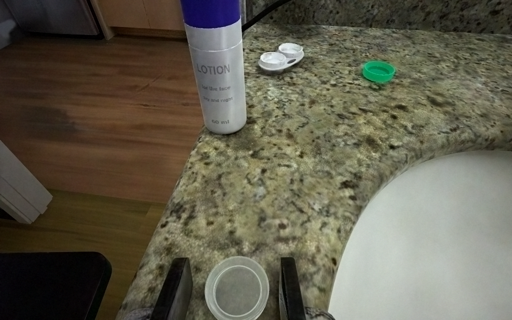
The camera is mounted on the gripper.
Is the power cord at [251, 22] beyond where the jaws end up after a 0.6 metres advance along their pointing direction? No.
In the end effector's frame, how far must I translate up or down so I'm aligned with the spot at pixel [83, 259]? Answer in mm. In the gripper frame, the vertical correction needed to align with the spot at pixel [83, 259] is 89 millimetres down.
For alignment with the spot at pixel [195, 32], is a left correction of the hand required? Yes.
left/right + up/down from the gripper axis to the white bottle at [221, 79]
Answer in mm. The alignment correction needed for the white bottle at [221, 79] in the gripper's own frame is 13 millimetres to the left and 86 millimetres up.
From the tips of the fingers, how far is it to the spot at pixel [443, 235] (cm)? Approximately 22.9 centimetres.
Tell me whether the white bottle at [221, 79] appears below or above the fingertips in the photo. In the photo, the white bottle at [221, 79] is above the fingertips.
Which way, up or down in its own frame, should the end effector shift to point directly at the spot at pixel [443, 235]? In the gripper's frame, the vertical direction toward the spot at pixel [443, 235] is down.
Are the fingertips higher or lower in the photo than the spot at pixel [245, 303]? In the photo, the fingertips appear higher than the spot at pixel [245, 303].
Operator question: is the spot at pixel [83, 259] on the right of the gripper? No.
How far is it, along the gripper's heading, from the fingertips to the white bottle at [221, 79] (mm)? About 83 millimetres.
